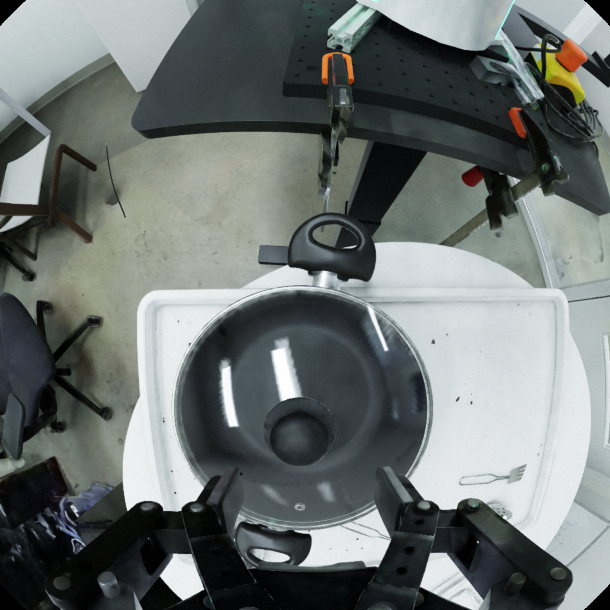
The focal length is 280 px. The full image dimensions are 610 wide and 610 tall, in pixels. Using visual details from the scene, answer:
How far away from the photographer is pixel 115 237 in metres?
1.091

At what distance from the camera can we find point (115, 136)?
3.749ft

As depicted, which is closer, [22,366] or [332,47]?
[332,47]

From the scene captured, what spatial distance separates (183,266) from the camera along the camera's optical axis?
1079mm

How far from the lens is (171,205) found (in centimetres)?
110.3

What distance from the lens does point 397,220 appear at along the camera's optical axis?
1099mm

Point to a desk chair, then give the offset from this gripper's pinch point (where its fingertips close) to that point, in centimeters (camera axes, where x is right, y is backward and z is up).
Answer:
(26, 351), offset (-100.6, -53.7, -7.5)

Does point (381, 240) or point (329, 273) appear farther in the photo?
point (381, 240)

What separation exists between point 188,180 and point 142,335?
3.391ft

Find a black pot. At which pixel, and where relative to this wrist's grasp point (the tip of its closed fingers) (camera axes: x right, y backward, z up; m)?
(302, 256), offset (-0.004, -0.124, 0.135)

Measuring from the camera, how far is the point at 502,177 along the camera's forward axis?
0.813ft

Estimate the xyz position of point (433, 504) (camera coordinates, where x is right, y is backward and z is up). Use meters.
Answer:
(0.048, -0.080, -0.074)

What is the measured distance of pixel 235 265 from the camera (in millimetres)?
1080

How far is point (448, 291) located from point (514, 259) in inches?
44.63

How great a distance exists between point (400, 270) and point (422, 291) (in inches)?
1.83

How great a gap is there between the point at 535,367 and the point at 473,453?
6.56 inches

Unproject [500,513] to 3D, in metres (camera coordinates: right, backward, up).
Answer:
(0.325, -0.302, -0.347)

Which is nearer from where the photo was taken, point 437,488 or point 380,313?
point 380,313

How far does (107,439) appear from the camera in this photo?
39.82 inches
